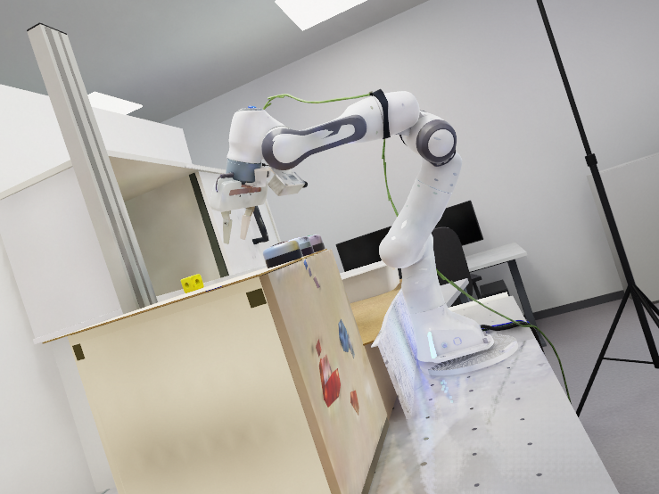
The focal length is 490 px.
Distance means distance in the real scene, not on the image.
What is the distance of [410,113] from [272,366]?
770mm

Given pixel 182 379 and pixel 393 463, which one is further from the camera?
pixel 393 463

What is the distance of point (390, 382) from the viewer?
1256mm

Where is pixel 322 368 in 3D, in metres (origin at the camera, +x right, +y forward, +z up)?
(-0.012, 0.827, -0.206)

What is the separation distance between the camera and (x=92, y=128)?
1.146m

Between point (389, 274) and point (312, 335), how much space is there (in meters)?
0.995

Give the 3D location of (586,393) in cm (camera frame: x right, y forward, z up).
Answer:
(123.4, 236.1, -70.5)

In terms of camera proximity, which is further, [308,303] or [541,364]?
[541,364]

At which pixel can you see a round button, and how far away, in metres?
[290,248], 0.890 metres

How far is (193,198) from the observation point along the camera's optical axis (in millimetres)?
1671

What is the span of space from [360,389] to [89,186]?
2.451 feet

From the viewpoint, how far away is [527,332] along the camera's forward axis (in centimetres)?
144.9

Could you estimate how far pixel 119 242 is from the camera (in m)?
1.116

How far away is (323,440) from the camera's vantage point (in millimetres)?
740

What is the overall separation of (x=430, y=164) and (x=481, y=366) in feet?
1.808

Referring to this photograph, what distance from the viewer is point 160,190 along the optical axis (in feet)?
5.587

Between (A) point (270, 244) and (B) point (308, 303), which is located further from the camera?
(A) point (270, 244)

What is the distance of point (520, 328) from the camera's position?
150.6cm
